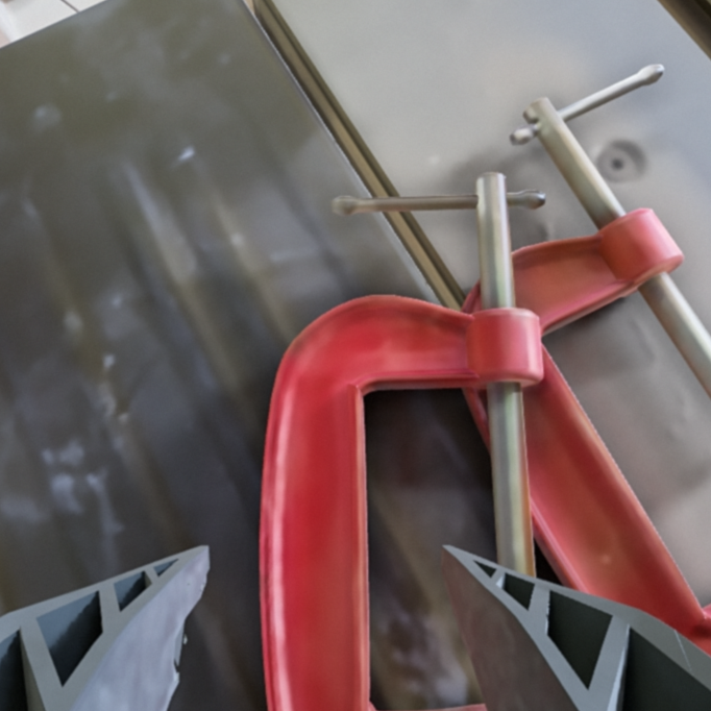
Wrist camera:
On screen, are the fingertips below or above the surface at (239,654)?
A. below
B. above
B
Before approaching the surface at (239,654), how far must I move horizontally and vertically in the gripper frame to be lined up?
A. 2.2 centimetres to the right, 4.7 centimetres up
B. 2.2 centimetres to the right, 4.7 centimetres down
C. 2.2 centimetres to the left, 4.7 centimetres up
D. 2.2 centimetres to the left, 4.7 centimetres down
D
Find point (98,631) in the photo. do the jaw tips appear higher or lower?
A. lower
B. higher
B
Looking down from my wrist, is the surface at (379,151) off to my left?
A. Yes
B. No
B
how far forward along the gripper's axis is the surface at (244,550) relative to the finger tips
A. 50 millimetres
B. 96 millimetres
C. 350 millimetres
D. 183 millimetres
A
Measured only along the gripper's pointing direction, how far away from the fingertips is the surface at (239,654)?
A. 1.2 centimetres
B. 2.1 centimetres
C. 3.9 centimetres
C
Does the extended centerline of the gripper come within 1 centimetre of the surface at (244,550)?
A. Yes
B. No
B
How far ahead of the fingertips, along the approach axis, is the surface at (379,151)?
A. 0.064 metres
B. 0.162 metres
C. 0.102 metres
C
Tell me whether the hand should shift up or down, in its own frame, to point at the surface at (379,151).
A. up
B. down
A
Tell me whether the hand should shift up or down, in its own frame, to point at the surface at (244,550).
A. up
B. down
B
